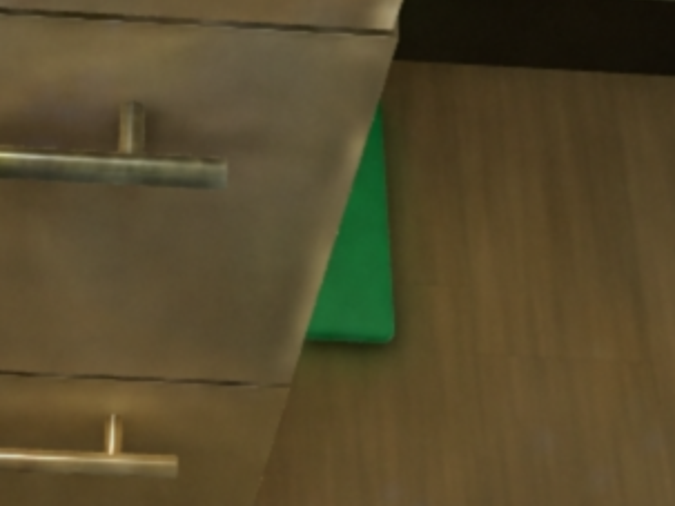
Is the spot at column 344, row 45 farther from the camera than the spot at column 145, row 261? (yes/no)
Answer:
No
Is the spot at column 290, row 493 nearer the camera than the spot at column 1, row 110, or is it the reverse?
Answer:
The spot at column 1, row 110
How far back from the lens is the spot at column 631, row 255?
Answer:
1297 millimetres
